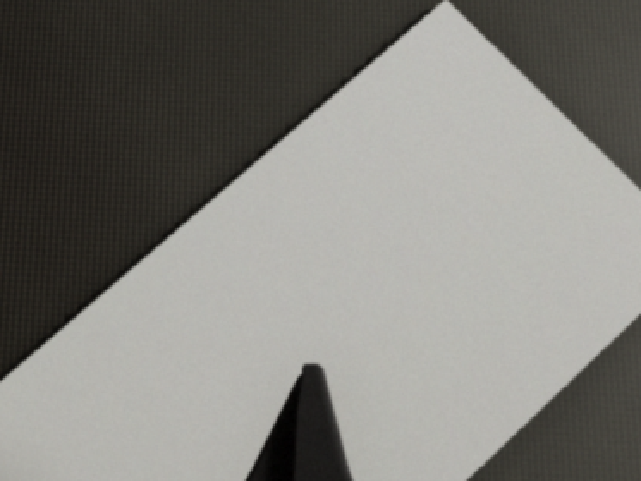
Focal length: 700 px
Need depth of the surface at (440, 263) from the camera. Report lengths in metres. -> 0.188 m.
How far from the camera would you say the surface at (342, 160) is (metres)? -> 0.196 m.
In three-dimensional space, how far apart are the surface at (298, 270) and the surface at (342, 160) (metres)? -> 0.033 m.
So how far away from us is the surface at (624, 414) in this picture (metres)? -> 0.179 m.
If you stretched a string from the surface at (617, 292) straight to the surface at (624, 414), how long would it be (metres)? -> 0.033 m.
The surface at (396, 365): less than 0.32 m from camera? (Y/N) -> Y.
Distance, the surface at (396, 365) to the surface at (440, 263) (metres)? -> 0.030 m.
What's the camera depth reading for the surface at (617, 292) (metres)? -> 0.183 m.
